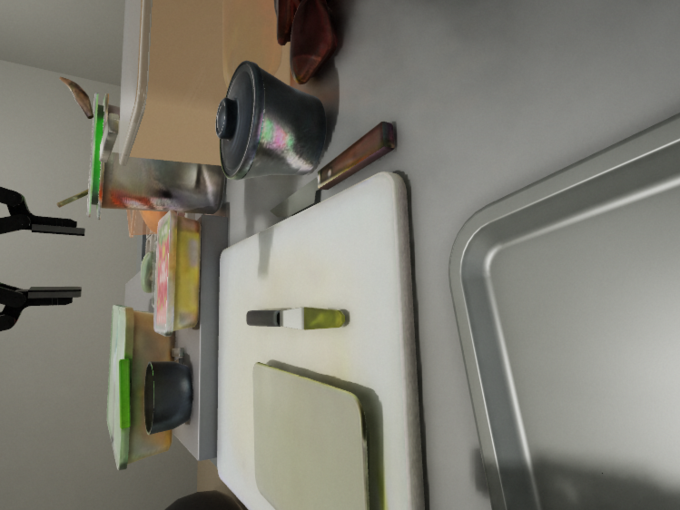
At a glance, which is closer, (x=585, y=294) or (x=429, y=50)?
(x=585, y=294)

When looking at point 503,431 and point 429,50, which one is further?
point 429,50

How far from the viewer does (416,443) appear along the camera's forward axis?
10.30 inches

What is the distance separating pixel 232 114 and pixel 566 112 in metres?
0.261

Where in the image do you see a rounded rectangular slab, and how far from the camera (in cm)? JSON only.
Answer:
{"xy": [303, 412], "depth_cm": 34.2}

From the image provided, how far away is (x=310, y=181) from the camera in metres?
0.412

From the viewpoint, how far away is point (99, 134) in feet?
1.815

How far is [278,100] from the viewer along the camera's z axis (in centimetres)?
35.1

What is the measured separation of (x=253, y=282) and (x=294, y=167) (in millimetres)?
164

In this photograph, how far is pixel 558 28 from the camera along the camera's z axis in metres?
0.201

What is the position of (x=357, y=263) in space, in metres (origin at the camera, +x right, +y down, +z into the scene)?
(0.012, 0.006, 0.313)

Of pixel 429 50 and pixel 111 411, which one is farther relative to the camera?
pixel 111 411

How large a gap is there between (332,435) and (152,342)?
0.505 m

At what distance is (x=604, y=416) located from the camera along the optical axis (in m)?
0.175

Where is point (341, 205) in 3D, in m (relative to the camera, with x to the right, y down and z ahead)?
(0.001, -0.039, 0.336)

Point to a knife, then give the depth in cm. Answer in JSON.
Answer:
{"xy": [344, 166], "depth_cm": 33.8}

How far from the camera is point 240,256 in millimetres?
541

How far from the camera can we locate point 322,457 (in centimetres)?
31.5

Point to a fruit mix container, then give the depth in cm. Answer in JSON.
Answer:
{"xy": [167, 287], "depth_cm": 57.3}

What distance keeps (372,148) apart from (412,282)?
101mm

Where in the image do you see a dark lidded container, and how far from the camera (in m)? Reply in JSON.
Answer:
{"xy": [287, 112], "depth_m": 0.357}
